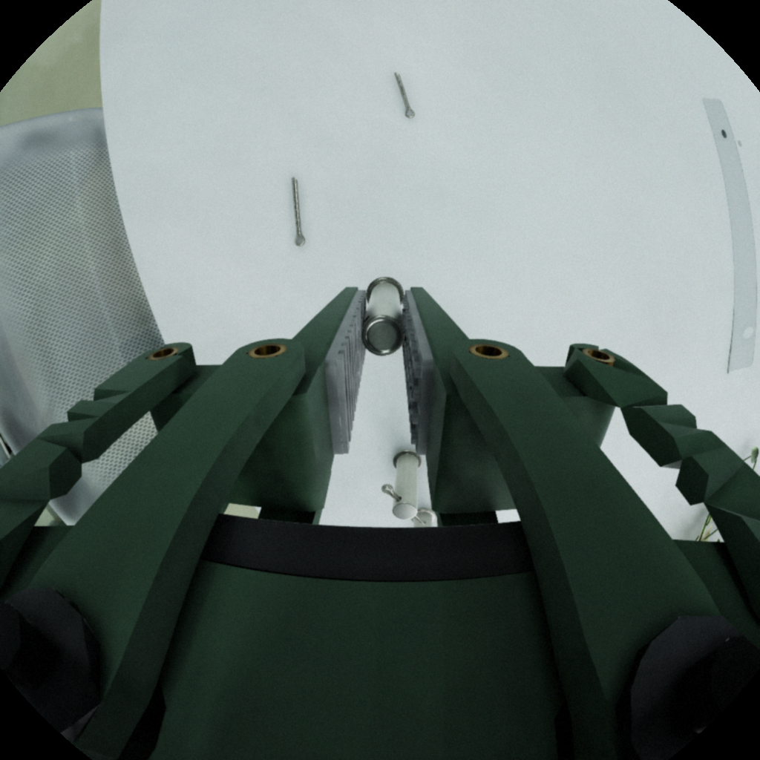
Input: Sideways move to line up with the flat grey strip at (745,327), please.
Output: About 397 mm right.
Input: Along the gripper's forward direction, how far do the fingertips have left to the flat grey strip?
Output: 92 mm from the fingertips.
